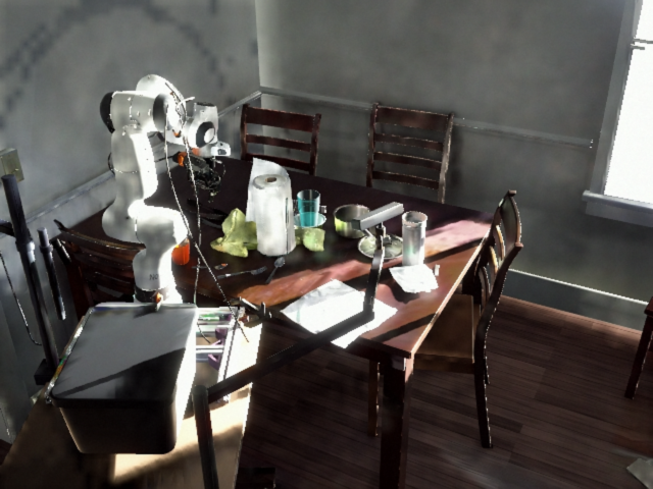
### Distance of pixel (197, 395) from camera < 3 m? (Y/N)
Y

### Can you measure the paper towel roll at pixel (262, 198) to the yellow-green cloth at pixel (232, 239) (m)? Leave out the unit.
0.22

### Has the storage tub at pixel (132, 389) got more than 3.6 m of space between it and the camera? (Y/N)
N

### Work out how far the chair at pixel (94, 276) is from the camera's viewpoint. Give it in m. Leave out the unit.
2.65

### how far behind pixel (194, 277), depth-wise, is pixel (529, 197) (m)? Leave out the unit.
0.90

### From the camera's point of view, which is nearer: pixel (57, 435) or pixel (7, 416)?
pixel (57, 435)

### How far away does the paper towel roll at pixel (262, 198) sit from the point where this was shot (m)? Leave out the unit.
2.56

